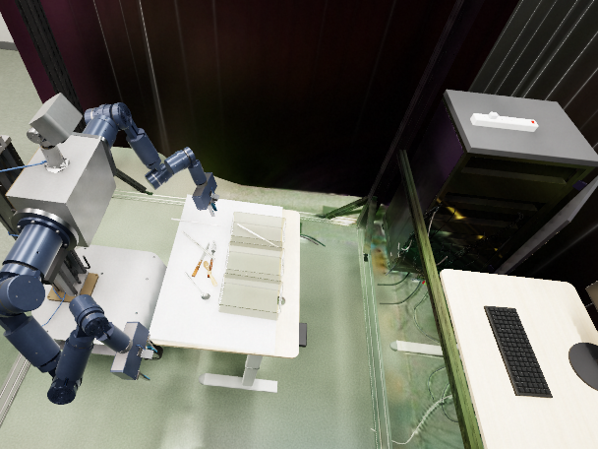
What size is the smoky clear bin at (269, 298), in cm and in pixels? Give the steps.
True span ~ 27.0 cm
Opposite edges: (220, 292), (282, 301)
Span in pixels = sqrt((282 - 220)**2 + (301 - 292)**2) = 63 px
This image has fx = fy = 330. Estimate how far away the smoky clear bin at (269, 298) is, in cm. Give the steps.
Distance = focal length * true span / span in pixels = 330 * 27.0 / 63 = 141.4 cm
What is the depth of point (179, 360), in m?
1.899
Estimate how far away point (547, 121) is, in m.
1.667
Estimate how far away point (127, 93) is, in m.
2.499
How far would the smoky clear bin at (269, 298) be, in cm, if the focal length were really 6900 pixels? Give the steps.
Distance = focal length * true span / span in pixels = 6900 * 27.0 / 63 = 2957.1 cm
